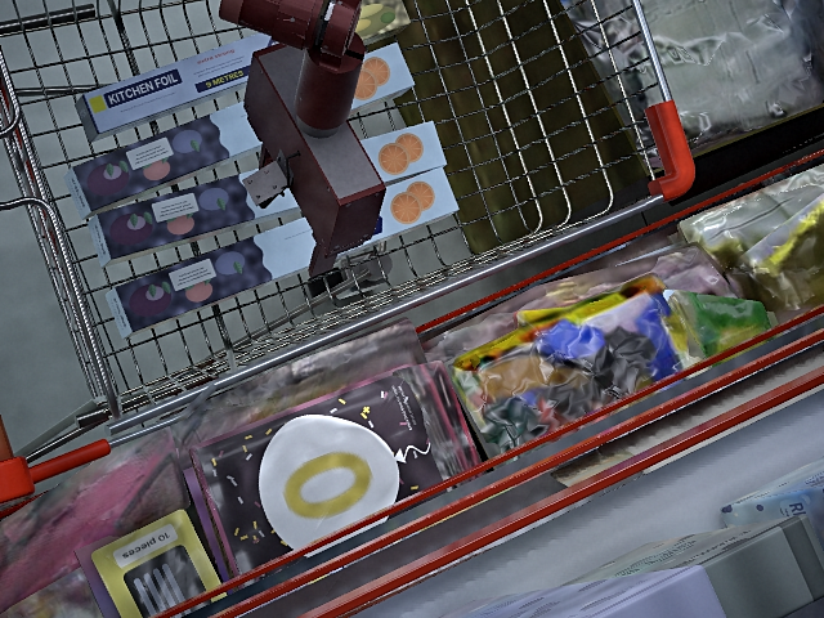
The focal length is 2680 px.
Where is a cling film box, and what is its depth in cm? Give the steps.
Position in the image: (219, 280)
Edges: (205, 253), (222, 301)
Apparent span = √((222 − 205)² + (301 − 253)²) = 51 px
True span ≈ 4.5 cm
Depth = focal length × true span ÷ apparent span = 2680 × 4.5 ÷ 51 = 236.5 cm
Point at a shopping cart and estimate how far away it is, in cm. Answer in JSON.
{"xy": [357, 268], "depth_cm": 278.1}
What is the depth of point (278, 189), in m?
2.256
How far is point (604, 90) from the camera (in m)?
2.479
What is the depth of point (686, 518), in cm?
110.3
